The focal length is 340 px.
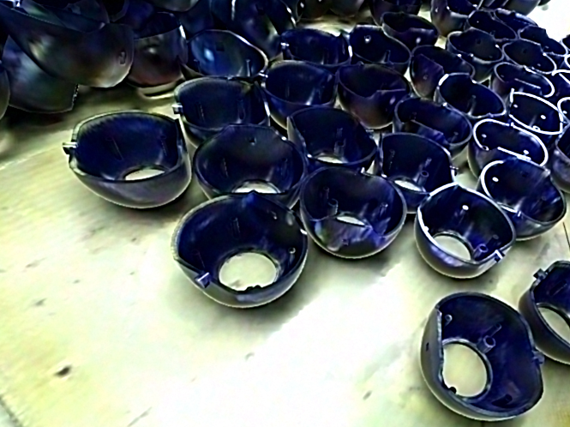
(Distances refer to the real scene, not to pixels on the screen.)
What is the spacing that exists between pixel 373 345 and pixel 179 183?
15.0 cm

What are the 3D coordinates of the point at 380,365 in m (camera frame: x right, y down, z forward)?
(0.053, 0.084, 0.169)

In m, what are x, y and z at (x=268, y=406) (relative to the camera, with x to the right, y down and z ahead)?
(-0.006, 0.096, 0.159)

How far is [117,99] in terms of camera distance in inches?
13.18

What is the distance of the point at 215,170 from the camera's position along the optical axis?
0.257 meters

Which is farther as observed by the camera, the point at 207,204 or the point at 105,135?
the point at 105,135

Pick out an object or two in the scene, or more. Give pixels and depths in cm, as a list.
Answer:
- dark blue shell (120, 147): 27.3 cm

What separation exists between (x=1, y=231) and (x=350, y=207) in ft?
0.653

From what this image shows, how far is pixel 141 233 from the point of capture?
238 mm

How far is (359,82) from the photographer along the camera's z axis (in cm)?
34.5

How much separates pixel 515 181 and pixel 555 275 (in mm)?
92

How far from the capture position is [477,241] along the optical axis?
0.223 metres

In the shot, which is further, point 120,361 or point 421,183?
point 421,183

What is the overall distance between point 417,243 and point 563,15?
2.272 feet

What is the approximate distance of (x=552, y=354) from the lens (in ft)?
0.493

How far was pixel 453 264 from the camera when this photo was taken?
0.608 ft

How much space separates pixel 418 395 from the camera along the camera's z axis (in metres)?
0.155

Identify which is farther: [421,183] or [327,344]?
[421,183]
